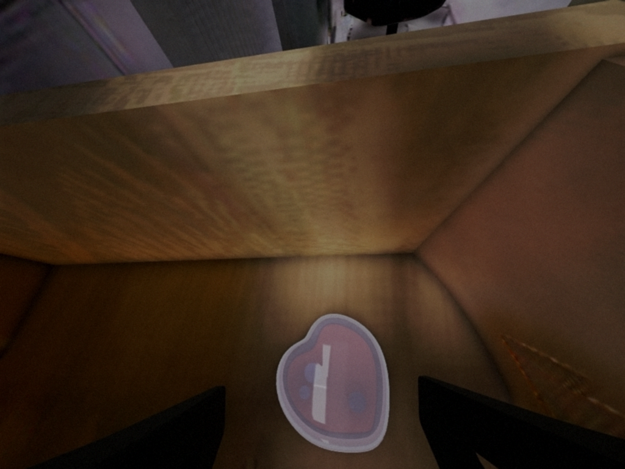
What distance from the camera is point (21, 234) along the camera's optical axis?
0.104 meters

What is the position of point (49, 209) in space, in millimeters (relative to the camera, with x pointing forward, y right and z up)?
(81, -108, 10)

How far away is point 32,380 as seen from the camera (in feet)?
0.399

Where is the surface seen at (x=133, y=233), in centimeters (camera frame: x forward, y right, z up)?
(10.3, -9.2, 0.0)

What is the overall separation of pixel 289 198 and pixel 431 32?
0.055 metres

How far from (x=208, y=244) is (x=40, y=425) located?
0.136m

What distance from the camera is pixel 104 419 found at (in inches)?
4.27

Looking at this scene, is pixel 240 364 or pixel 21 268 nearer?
pixel 240 364

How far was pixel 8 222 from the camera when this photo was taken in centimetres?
9.2

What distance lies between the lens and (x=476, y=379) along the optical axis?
0.316 ft

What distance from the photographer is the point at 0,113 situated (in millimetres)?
50

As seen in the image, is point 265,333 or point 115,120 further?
point 265,333

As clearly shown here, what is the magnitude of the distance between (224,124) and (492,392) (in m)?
0.153

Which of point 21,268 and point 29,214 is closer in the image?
point 29,214

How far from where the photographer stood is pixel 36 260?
14.6 cm

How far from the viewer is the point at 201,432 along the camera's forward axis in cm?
4.9

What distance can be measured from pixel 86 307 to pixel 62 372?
1.49 inches
